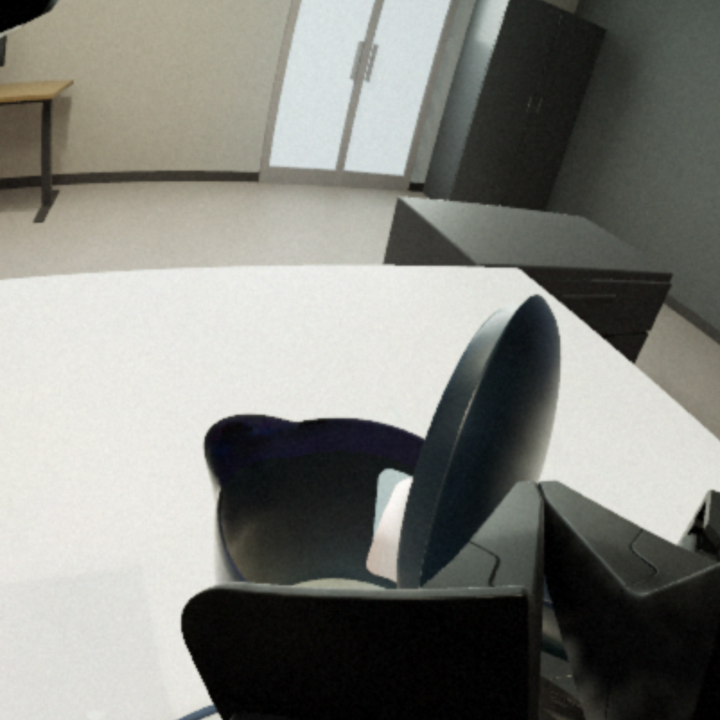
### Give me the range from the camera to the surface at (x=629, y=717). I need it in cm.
4.7

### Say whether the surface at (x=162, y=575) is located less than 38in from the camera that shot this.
yes

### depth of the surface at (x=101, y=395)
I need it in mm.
554

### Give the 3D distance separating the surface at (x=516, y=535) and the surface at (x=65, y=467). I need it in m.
0.508

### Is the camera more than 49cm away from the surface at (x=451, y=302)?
yes

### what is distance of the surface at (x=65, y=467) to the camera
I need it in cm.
46.1

